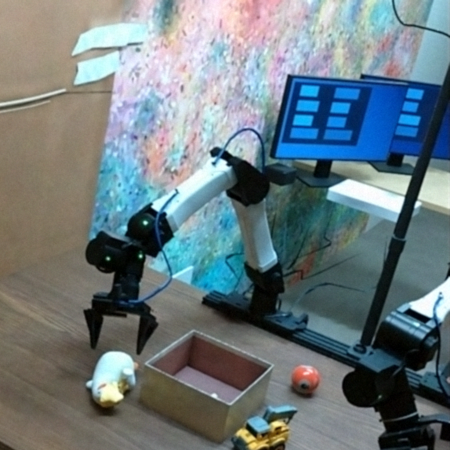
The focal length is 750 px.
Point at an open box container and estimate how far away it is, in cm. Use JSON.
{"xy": [185, 375], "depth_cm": 158.7}
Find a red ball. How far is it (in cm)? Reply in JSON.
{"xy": [301, 377], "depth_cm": 156.7}
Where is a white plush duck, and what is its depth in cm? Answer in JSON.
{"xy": [115, 370], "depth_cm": 145.7}
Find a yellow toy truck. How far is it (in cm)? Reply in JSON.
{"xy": [265, 430], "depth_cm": 134.8}
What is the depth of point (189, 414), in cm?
141.3
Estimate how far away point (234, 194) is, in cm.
163.4
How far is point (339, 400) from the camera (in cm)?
159.4
